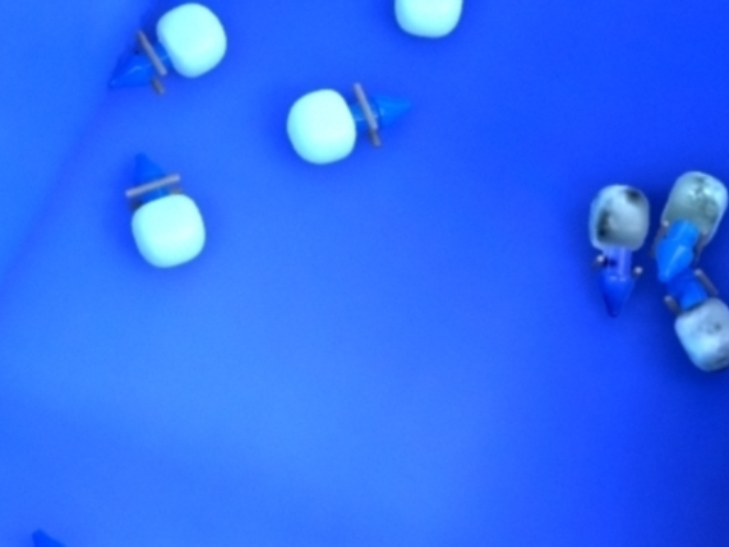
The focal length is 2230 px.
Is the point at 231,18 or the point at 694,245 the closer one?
the point at 694,245

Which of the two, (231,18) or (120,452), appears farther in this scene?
(231,18)

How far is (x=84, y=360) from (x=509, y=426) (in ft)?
0.253

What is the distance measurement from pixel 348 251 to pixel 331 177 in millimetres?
15

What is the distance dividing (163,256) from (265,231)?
21 millimetres

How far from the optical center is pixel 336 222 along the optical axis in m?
0.411

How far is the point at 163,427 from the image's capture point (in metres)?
0.395

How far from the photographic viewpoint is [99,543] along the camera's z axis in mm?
386

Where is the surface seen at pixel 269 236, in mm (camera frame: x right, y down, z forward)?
(-17, -7, 410)

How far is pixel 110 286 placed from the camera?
0.405 metres

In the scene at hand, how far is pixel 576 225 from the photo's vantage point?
0.412 metres

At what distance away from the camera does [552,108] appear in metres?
0.422

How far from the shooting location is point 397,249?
1.344 ft

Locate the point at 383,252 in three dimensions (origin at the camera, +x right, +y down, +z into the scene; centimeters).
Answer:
(0.3, -0.4, 40.9)

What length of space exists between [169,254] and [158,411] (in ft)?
0.092

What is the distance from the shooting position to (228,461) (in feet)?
1.288

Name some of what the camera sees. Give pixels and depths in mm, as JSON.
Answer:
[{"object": "blue-tipped white block", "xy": [178, 222], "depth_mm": 400}, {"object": "blue-tipped stained block", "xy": [611, 228], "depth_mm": 400}]
